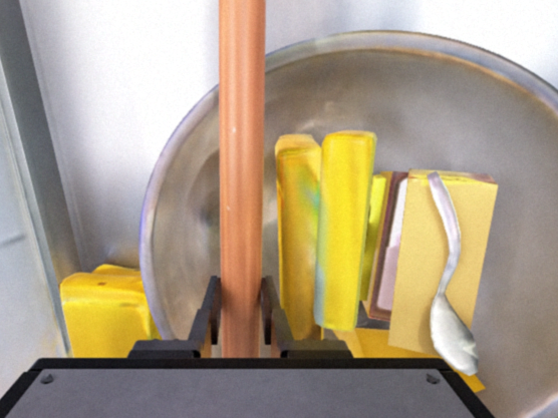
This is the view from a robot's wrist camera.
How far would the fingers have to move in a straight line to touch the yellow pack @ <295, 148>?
0.093 meters.
